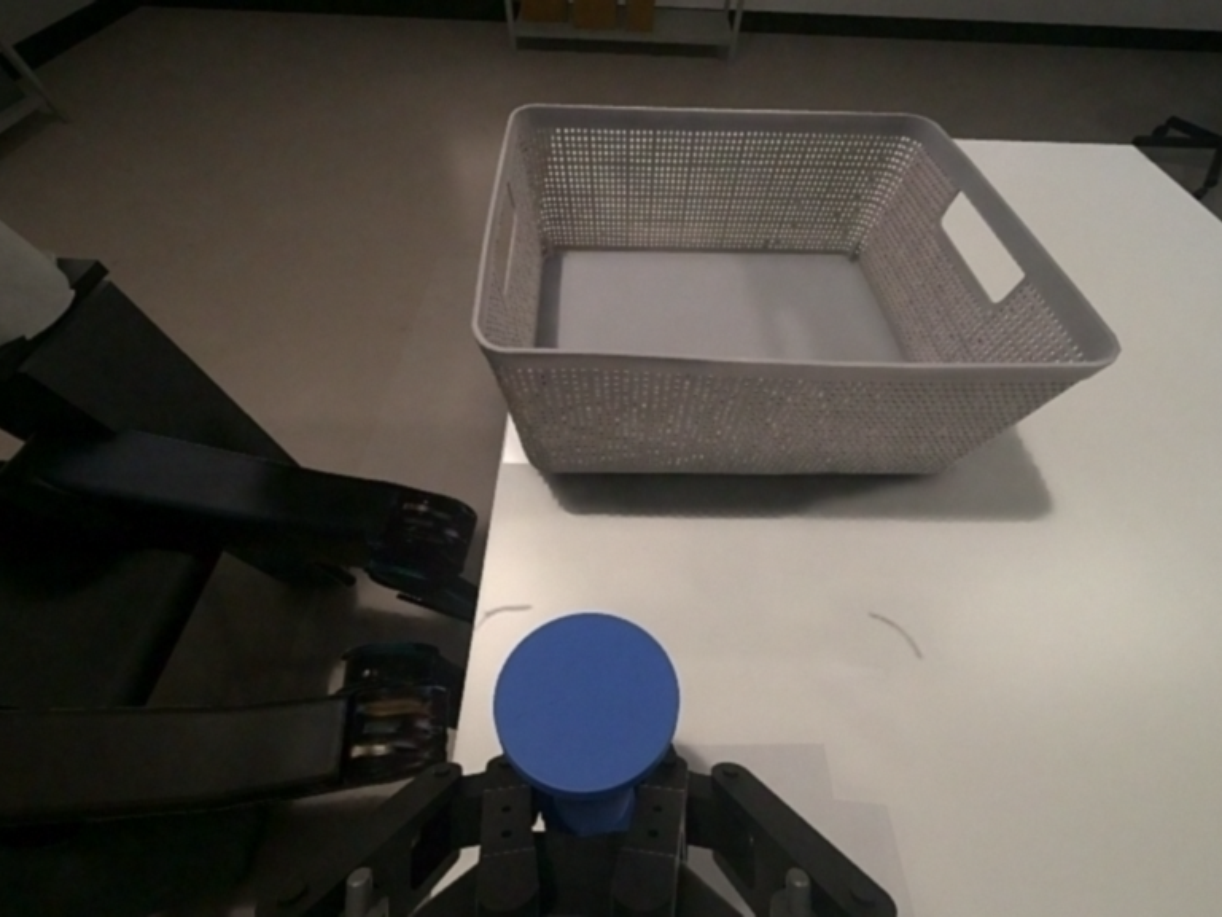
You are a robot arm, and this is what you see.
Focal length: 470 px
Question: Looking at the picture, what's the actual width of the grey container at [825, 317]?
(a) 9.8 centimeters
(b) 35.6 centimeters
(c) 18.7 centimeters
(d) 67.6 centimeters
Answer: (b)

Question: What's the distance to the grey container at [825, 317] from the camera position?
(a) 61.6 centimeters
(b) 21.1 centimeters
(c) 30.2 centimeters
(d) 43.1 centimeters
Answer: (d)

